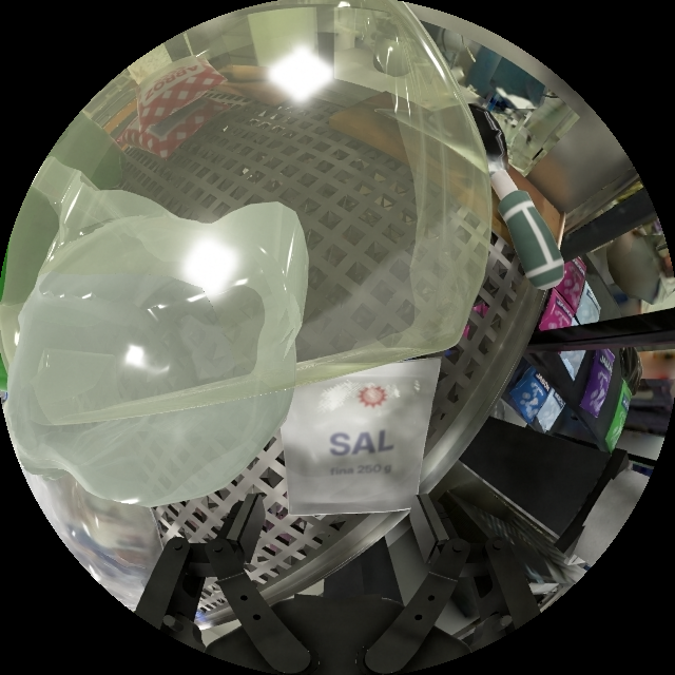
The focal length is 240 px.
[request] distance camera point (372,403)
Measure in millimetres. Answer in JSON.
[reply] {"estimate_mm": 124}
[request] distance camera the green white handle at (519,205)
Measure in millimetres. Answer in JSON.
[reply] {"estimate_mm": 117}
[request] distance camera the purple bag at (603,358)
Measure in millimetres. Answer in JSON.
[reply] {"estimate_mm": 422}
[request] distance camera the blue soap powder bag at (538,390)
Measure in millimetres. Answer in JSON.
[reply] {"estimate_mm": 815}
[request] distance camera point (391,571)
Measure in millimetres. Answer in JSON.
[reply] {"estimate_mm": 415}
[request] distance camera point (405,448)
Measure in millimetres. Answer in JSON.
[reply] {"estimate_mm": 118}
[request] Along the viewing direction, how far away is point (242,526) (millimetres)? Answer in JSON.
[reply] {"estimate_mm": 78}
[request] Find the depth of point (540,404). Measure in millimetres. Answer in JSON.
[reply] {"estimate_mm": 816}
